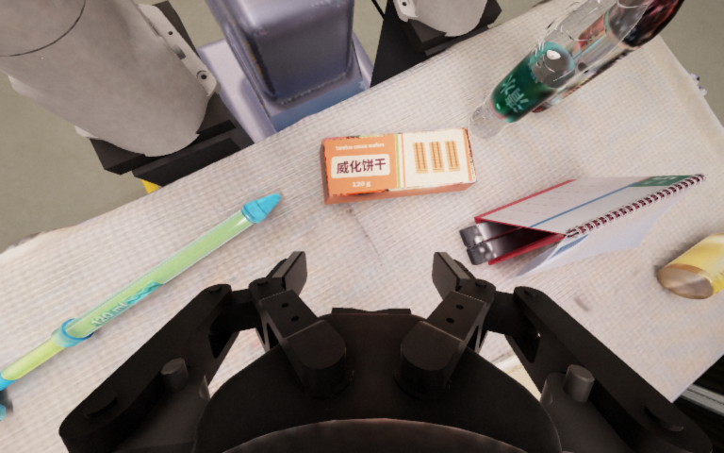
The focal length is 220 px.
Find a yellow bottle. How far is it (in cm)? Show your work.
Pixel: (693, 264)
Edges: (686, 251), (715, 293)
Size in the image = sqrt((715 - 686)^2 + (293 - 251)^2) = 51 px
Physical size: about 7.8 cm
Distance from the camera = focal length * physical size / size in the image = 220 * 7.8 / 51 = 33.6 cm
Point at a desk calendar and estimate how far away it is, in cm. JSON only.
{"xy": [592, 211], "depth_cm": 24.9}
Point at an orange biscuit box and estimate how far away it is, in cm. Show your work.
Pixel: (367, 179)
Edges: (320, 171), (473, 156)
Size in the image = sqrt((473 - 320)^2 + (171 - 156)^2) = 154 px
Physical size: about 23.0 cm
Distance from the camera = focal length * physical size / size in the image = 220 * 23.0 / 154 = 32.9 cm
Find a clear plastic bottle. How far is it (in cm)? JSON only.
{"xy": [511, 97], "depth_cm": 27.7}
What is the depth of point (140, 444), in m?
0.049
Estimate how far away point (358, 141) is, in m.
0.312
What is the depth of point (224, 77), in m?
0.694
